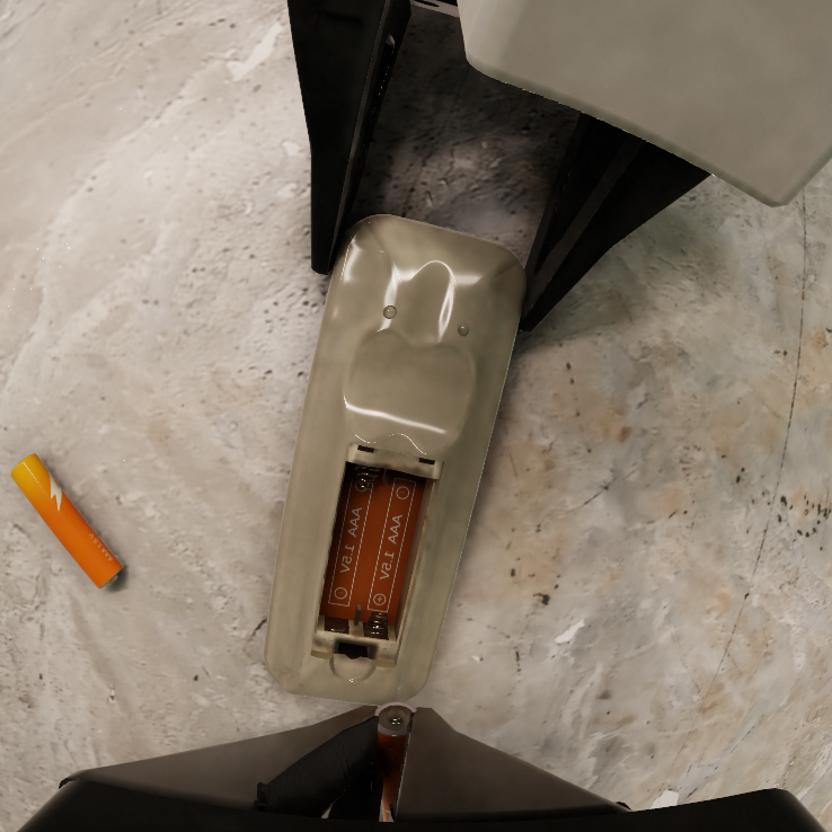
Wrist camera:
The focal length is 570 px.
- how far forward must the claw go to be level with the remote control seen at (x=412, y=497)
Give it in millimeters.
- 39 mm
